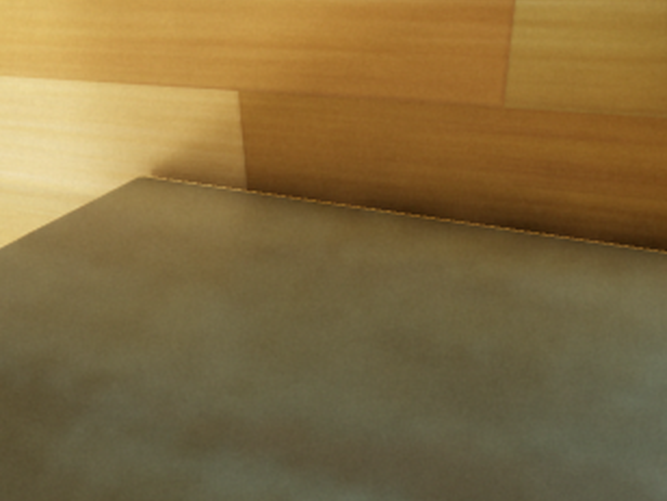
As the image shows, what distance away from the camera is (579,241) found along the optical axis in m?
0.13

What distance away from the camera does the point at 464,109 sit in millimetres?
126

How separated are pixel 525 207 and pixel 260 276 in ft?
0.19

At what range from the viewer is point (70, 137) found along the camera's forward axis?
160 millimetres

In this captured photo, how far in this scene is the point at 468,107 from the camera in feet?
0.41

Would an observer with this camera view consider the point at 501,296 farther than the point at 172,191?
No

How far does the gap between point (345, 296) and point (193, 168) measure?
0.07 metres

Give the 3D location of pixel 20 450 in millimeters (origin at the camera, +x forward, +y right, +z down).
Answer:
(70, -34, 22)

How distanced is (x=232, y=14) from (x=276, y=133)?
0.03 metres

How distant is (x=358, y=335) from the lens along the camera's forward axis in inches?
3.69

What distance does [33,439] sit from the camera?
71 mm

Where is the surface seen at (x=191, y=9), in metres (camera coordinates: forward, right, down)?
(0.133, -0.030, -0.051)

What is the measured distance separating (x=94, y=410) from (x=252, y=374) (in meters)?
0.02

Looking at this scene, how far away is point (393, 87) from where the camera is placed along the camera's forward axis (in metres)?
0.13

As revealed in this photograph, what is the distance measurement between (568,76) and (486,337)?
54 mm

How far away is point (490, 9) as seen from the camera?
11.6 cm

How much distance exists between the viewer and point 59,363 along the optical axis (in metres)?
0.08

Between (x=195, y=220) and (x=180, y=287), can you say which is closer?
(x=180, y=287)

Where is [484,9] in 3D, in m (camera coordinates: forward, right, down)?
(0.116, 0.027, -0.044)

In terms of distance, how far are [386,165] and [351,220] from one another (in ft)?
0.05

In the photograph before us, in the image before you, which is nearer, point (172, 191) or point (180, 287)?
point (180, 287)
